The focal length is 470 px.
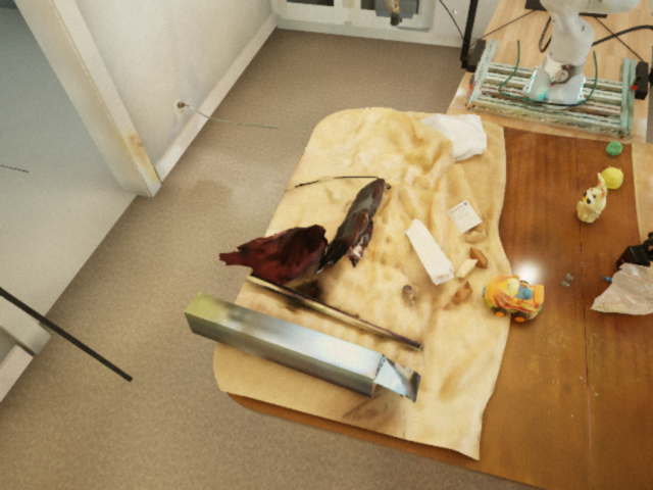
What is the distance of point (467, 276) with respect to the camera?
1.118 metres

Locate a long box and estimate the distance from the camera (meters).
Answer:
[364, 373], 0.900 meters

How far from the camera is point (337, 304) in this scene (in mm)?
1084

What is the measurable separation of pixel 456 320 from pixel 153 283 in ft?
4.850

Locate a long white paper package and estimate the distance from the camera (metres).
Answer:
[416,236], 1.137 metres

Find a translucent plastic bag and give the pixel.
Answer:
(637, 284)

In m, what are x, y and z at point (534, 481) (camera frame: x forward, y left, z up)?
(0.850, -0.377, -0.429)

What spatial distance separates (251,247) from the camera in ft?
3.877

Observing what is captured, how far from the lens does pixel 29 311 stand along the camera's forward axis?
1.469 metres

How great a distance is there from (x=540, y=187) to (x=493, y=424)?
683 millimetres

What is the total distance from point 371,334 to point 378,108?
80.1 cm

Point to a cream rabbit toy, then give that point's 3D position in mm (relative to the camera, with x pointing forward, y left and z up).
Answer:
[595,195], at (1134, -651, 120)

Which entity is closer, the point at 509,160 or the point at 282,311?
the point at 282,311

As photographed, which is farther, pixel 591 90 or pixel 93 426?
pixel 93 426

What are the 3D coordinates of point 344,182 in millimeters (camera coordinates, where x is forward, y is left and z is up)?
(1332, -51, 179)

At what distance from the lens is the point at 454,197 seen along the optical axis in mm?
1257

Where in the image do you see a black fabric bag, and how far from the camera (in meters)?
(355, 246), 1.161 meters

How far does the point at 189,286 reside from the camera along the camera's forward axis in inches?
80.95

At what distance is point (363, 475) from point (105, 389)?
101.8cm

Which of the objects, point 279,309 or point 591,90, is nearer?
point 279,309

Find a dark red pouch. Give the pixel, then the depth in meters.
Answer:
(283,256), 1.140 meters

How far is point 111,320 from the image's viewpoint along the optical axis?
1975 millimetres

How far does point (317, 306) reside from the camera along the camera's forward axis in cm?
106.5
